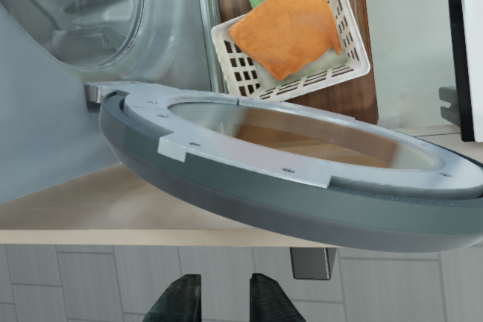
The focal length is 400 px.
What's the hand-relative offset to the white basket at (335, 60) in centimeters?
12.4 centimetres to the right, 11.3 centimetres up and 30.5 centimetres forward

How much space is there between your fingertips and the washing machine door at (223, 139) in centimeters?
6.9 centimetres

Relative to the gripper's current aim, how far over and up or down is the orange towel at (308, 15) in centimeters?
8.2 centimetres to the right and 15.6 centimetres up

how far left-right is the point at (233, 34) relative to the hand
[centimeters]
0.7 centimetres to the right

Using the camera on my hand, how far up or down is the point at (233, 34) from where I point in centimeters?
13.8 centimetres up

How far away along the pointing direction is the orange towel at (308, 15) from the gripper fingertips in centimeters?
25.7 centimetres

